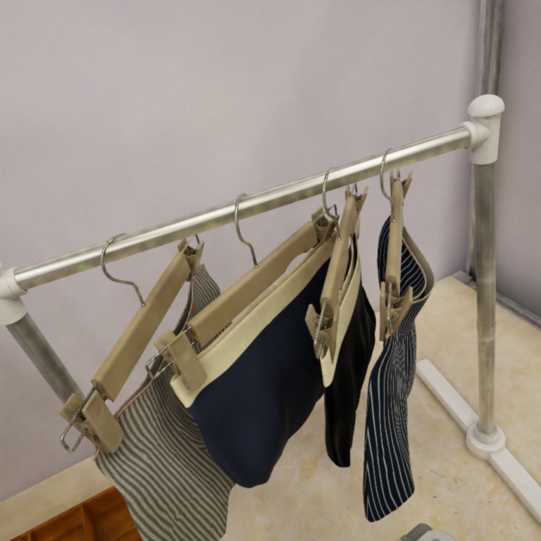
The hanger located at (x=329, y=299) is how far from the point at (x=323, y=197)?
A: 6.3 centimeters
B: 4.2 centimeters
C: 9.5 centimeters
D: 14.2 centimeters
C

Quick one: the point at (x=124, y=504) or the hanger located at (x=329, y=299), which is farther out from the camera?
A: the hanger located at (x=329, y=299)
B: the point at (x=124, y=504)
B

Work out how far the point at (x=66, y=94) is from the point at (x=234, y=299).
A: 56.0 centimeters
B: 38.3 centimeters
C: 17.9 centimeters
D: 26.2 centimeters
B

Say the depth of the point at (x=323, y=197).
A: 153.3 centimeters
B: 79.7 centimeters
C: 41.4 centimeters
C

Camera distance of the point at (x=66, y=94)?
A: 59.3 centimeters
B: 125.7 centimeters
A

So how far away from us is the point at (x=440, y=381) in this picture?
A: 151.0 centimeters
B: 83.3 centimeters
C: 496.5 centimeters
D: 273.8 centimeters
B

What depth does the camera see the point at (x=234, y=299) at?
A: 43.2 centimeters
B: 24.8 centimeters
A

